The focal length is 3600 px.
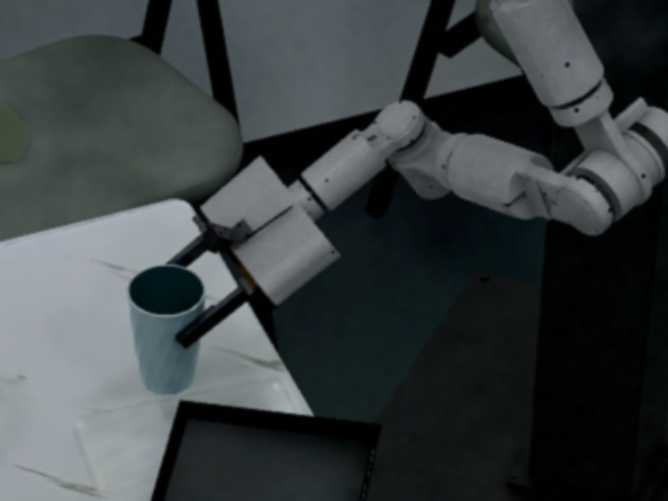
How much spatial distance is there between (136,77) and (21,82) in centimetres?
15.8

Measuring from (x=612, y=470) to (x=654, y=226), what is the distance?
1.314 ft

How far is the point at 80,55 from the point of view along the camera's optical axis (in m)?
4.966

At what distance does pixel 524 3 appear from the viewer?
3.604m

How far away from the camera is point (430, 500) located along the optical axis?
14.813 feet

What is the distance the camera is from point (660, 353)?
4.406 m

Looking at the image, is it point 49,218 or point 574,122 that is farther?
point 49,218

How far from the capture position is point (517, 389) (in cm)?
467.2

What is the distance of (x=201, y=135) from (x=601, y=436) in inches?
29.71

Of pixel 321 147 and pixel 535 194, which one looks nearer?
pixel 535 194

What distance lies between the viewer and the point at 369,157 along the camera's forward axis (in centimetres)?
385.2

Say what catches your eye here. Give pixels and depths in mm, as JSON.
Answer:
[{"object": "cup", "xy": [177, 298], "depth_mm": 3913}]

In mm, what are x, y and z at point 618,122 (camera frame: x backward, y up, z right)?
(-3715, 131, 294)

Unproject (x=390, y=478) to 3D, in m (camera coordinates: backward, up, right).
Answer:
(-4.543, -0.287, 0.071)

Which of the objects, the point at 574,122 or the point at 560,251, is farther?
the point at 560,251

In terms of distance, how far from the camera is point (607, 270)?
13.981 ft

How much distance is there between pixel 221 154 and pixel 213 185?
47mm

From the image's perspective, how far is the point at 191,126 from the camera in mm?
4854
